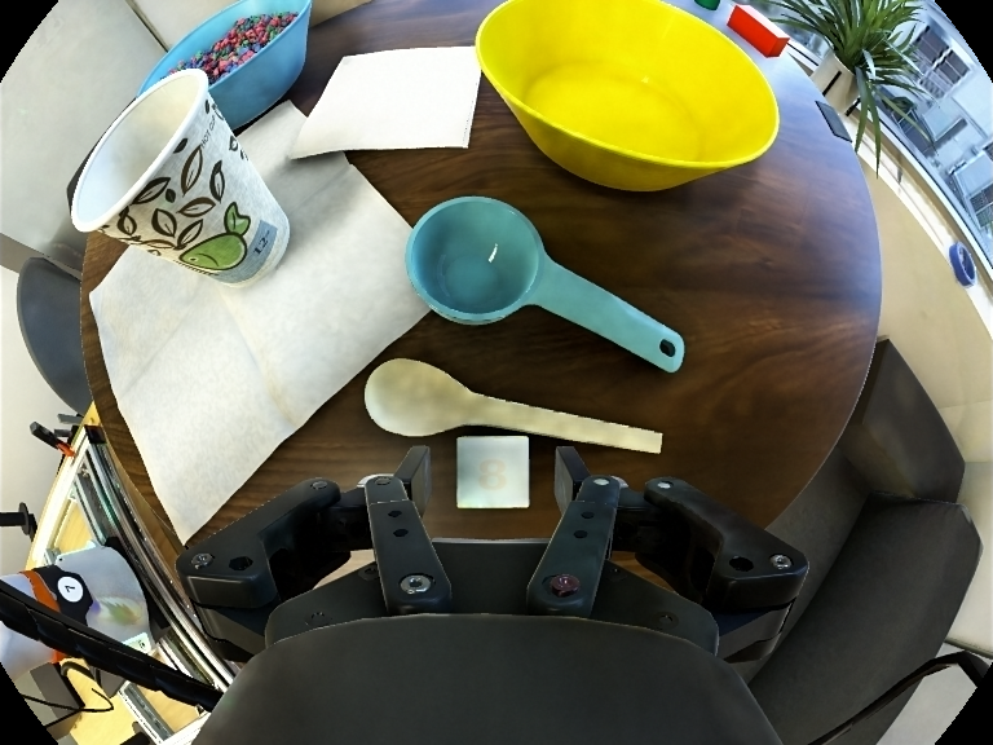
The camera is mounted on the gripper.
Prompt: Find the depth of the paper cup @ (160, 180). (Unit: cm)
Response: 10.0

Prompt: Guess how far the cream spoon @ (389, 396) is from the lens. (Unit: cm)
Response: 18.7

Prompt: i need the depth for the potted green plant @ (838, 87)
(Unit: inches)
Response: 15.3

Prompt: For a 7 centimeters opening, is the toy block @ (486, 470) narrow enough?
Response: Yes

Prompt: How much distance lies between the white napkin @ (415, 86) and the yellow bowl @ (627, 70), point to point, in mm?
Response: 155

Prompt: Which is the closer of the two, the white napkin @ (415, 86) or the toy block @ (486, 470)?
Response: toy block

